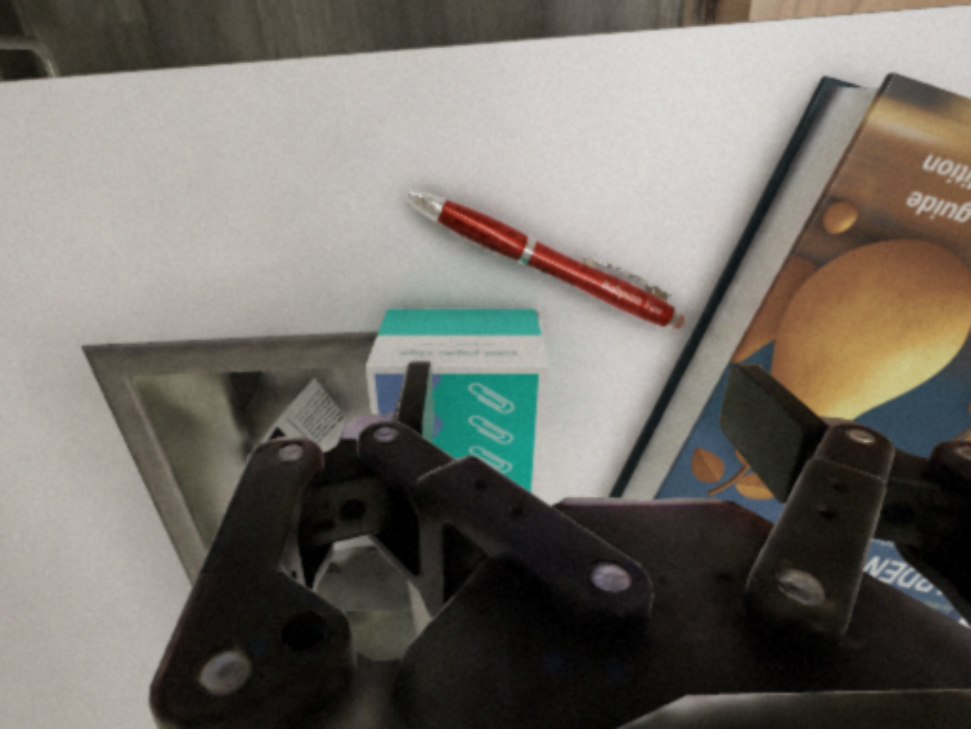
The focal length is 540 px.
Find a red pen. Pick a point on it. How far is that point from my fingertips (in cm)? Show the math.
Where the fingertips would meet: at (571, 371), depth ~ 17.2 cm
Red pen: at (516, 243), depth ~ 23.1 cm
Forward = object depth - fingertip depth = 23.1 - 17.2 = 5.9 cm
Right of the fingertips ~ -1.2 cm
Down from the fingertips ~ -5.4 cm
Total distance = sqrt(forward**2 + right**2 + down**2) = sqrt(5.9**2 + (-1.2)**2 + (-5.4)**2) = 8.1 cm
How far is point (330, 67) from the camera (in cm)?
21.2
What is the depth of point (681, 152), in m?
0.223
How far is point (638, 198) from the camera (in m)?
0.233
